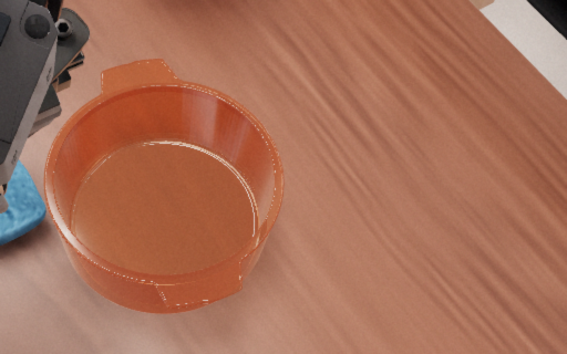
- Let me know whether the orange pot @ (147, 199) is farther from the camera than 81 cm. Answer yes or no.
= No.
- Let me know whether the spot at pixel (547, 332) is farther from the camera than 67 cm. Answer yes or no.
= No.
- Let me know whether the spot at pixel (482, 238) is farther from the camera than 30 cm. Answer yes or no.
= Yes.
- Let me know whether the spot at pixel (385, 232) is farther from the camera than 20 cm. Answer yes or no.
= Yes.
